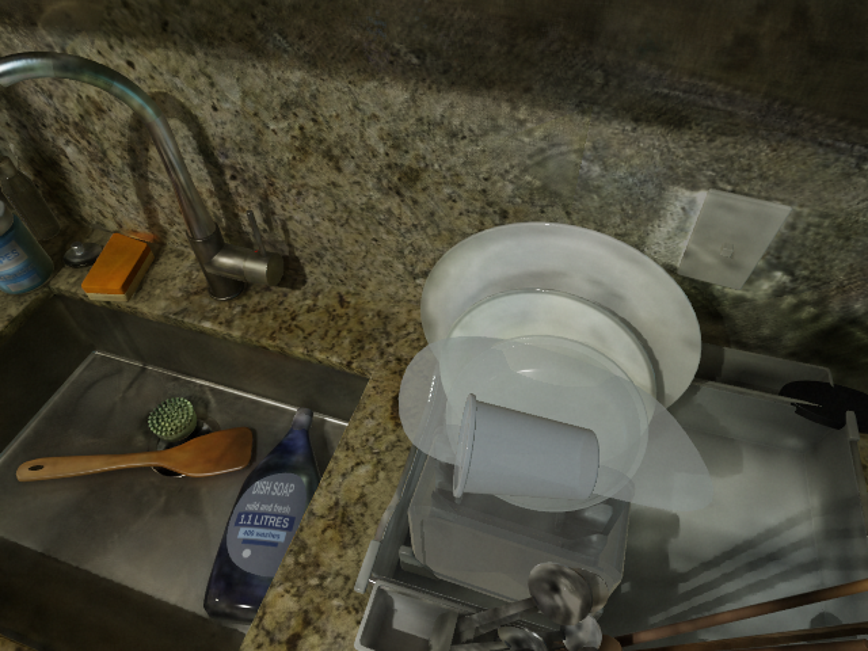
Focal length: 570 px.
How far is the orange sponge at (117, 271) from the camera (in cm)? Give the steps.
Real size ≈ 10.6 cm
Edges: (100, 300), (136, 240)
Apparent size = sqrt((136 - 100)^2 + (300 - 240)^2) = 70 px
Depth = focal length * real size / apparent size = 570 * 10.6 / 70 = 86.3 cm
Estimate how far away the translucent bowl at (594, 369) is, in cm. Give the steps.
Real size ≈ 10.6 cm
Edges: (503, 351), (625, 371)
Apparent size = sqrt((625 - 503)^2 + (371 - 351)^2) = 124 px
Depth = focal length * real size / apparent size = 570 * 10.6 / 124 = 48.7 cm
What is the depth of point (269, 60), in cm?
58.7
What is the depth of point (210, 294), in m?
0.817
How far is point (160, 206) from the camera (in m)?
0.825
